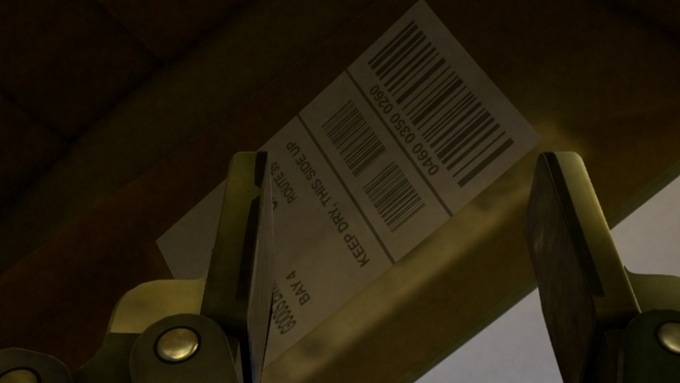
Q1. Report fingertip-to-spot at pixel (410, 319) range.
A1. 0.136 metres

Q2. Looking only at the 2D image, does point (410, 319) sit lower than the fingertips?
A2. yes

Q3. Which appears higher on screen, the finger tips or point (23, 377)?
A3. the finger tips

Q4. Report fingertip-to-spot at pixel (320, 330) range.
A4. 0.156 metres

